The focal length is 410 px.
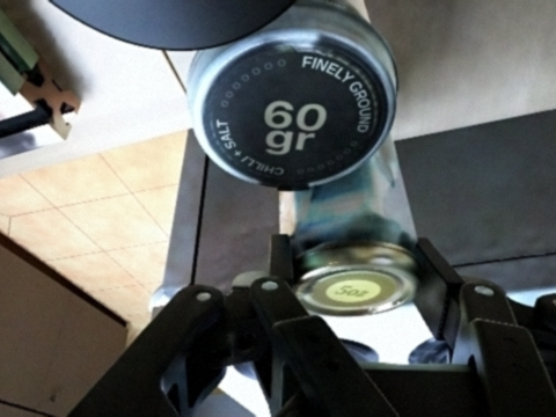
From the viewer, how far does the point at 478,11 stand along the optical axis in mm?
172

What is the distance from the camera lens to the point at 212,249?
1.590ft

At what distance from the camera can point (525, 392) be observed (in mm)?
78

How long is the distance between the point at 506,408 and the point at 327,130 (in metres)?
0.071

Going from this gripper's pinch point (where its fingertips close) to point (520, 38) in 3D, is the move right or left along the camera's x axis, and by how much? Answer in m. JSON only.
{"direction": "right", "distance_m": 0.078}

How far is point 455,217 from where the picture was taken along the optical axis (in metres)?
0.429

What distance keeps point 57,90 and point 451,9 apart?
21.6 cm

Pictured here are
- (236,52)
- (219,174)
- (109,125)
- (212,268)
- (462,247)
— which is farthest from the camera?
(219,174)

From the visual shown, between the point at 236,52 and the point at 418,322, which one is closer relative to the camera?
the point at 236,52

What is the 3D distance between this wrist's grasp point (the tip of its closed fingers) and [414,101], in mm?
92

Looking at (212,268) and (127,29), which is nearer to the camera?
(127,29)

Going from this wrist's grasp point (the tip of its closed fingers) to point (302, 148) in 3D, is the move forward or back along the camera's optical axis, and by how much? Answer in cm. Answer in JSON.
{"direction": "back", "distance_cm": 5.5}

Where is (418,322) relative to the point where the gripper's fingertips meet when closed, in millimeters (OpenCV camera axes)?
(112, 94, 246)

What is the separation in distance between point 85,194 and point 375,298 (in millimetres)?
1714

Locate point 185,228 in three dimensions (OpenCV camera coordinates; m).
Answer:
(-0.116, 0.026, 0.515)

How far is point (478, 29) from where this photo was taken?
17.9 centimetres

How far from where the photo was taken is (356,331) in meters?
0.432

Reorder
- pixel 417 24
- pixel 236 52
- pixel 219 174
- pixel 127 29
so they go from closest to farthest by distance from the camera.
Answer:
pixel 127 29, pixel 236 52, pixel 417 24, pixel 219 174

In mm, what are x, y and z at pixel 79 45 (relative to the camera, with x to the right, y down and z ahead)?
(-114, -93, 233)

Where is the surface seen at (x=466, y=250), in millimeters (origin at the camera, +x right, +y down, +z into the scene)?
(181, 41, 405)

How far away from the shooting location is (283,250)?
0.478ft

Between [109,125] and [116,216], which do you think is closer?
[109,125]

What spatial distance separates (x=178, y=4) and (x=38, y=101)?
208 millimetres

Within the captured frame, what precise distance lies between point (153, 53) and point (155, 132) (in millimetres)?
61

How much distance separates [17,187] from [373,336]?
1.653 meters

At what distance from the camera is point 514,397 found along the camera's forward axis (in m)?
0.077

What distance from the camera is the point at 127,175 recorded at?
1.576 m
